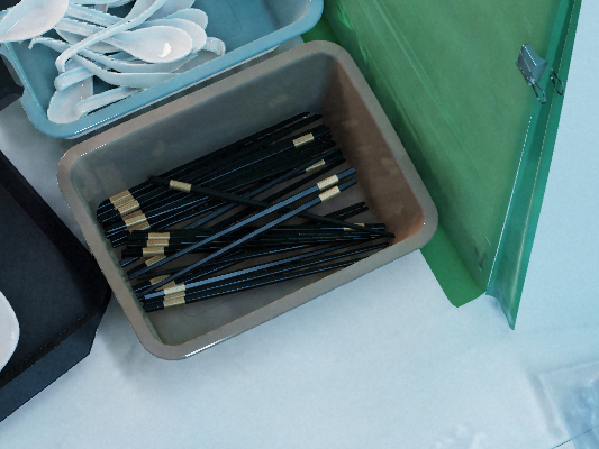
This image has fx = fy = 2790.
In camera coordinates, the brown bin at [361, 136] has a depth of 9 ft.
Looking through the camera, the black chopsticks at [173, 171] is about 9 ft away.
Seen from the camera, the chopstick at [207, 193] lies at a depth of 9 ft.
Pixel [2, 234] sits 9 ft from the camera.
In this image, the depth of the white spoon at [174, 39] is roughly 9 ft.
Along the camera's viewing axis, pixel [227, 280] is 9 ft out.
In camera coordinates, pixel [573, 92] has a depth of 9 ft.
